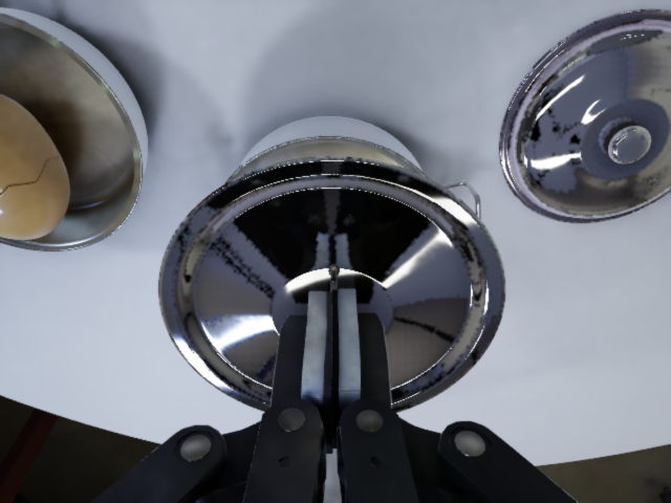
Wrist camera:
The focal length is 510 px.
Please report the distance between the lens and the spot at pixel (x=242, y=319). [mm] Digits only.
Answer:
150
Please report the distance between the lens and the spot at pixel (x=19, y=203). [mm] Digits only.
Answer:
193
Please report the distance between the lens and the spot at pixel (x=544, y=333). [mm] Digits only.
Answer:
290
